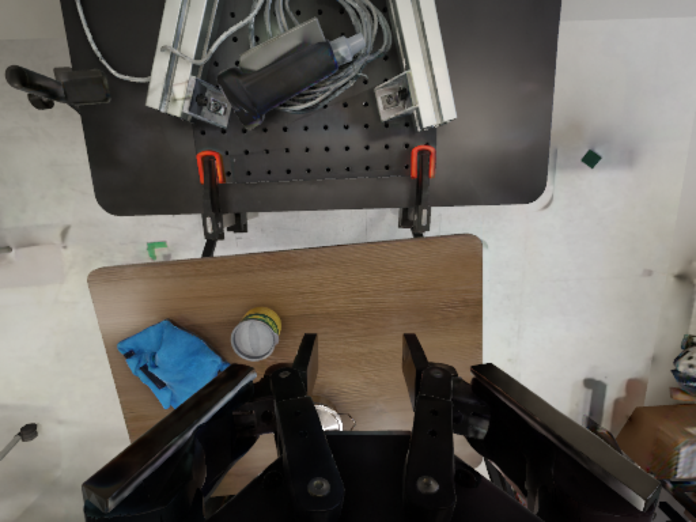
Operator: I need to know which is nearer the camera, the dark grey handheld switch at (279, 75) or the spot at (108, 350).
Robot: dark grey handheld switch at (279, 75)
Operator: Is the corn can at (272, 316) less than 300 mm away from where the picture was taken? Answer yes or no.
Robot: No.
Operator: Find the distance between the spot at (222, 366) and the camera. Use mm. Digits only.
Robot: 538
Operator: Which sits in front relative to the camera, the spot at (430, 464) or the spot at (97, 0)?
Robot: spot at (430, 464)
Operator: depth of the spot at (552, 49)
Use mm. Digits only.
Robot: 403
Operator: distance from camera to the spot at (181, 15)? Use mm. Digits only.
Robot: 348
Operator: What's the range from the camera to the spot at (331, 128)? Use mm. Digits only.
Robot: 404
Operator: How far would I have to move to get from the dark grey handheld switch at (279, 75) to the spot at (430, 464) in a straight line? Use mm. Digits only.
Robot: 370
